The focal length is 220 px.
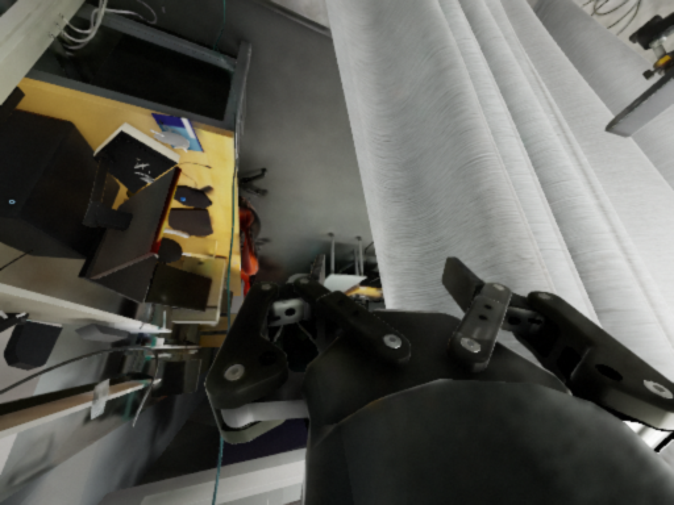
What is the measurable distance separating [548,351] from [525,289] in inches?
3.92

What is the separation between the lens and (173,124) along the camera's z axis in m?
0.960

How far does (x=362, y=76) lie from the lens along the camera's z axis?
38.9cm

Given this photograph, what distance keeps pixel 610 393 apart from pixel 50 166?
4.798 ft

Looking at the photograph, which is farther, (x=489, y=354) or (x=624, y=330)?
(x=624, y=330)

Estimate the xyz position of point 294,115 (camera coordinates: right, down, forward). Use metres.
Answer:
(-0.339, -1.089, 1.766)

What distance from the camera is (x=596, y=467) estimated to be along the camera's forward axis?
0.095 ft

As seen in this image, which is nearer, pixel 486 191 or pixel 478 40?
pixel 486 191

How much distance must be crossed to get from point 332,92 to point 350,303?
1.933 metres

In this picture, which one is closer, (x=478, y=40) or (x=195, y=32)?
(x=478, y=40)

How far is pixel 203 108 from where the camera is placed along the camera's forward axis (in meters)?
1.134

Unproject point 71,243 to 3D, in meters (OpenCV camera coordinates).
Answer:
(-1.180, -0.038, 0.992)

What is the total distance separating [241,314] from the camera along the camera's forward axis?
0.300 feet

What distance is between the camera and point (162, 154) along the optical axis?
1.047 meters

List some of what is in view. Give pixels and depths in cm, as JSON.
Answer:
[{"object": "flat blue box", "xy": [169, 125], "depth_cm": 96.5}, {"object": "screen", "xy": [152, 201], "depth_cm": 89.1}, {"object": "chair", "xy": [249, 247], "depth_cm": 189.1}, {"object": "flat black polygonal slab", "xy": [186, 196], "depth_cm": 139.0}]

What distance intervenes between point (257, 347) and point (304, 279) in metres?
0.045

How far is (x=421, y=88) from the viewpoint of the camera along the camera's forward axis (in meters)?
0.327

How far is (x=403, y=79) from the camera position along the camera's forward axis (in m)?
0.370
